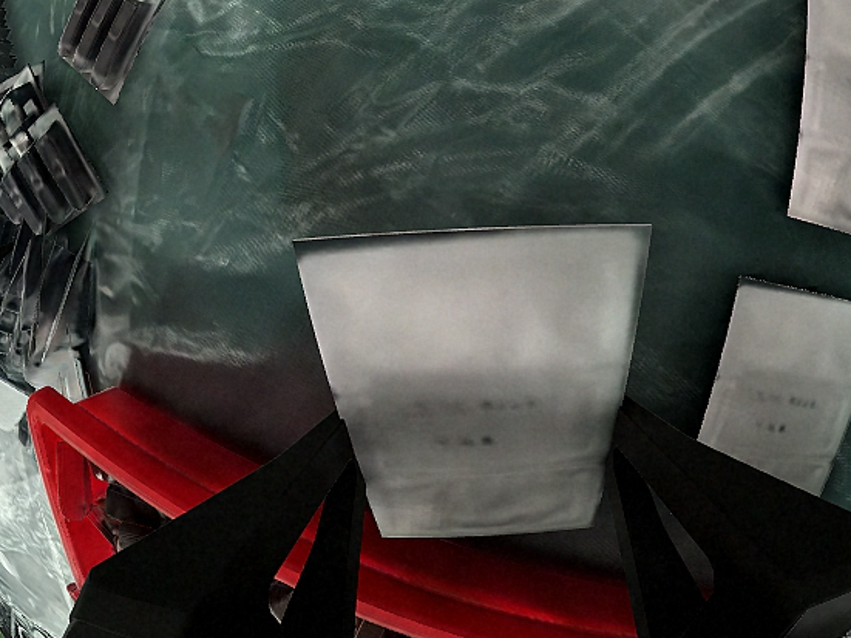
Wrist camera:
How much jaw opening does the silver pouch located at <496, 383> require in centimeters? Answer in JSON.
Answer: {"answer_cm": 5.9}
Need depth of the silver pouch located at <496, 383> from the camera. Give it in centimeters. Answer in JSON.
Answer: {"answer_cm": 9.3}
